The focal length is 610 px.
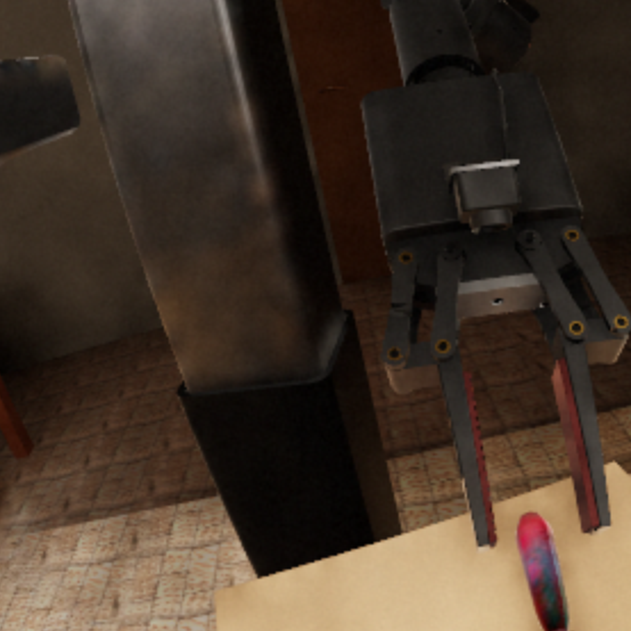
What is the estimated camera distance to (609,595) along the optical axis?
0.198 metres

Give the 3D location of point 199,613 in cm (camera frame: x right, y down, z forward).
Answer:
(-28.7, 67.5, 128.7)

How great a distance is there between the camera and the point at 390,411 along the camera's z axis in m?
1.880

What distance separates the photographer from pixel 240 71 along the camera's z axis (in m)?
0.448

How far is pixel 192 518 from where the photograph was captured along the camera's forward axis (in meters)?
1.626

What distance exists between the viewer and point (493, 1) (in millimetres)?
385

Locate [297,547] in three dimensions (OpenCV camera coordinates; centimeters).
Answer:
(-2.3, 25.0, 63.2)

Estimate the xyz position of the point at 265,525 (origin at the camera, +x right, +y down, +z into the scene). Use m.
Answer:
(-0.057, 0.221, 0.626)

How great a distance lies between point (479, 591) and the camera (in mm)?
220

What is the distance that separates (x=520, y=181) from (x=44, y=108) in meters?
0.208

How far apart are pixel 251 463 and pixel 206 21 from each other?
403 mm

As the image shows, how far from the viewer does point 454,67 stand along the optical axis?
31.5 cm

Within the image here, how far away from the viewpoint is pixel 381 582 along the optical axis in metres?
0.238

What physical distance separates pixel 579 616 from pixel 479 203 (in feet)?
0.539

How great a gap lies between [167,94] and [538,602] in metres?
0.436

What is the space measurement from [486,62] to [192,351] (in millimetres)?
352

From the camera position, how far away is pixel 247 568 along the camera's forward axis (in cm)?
139.3
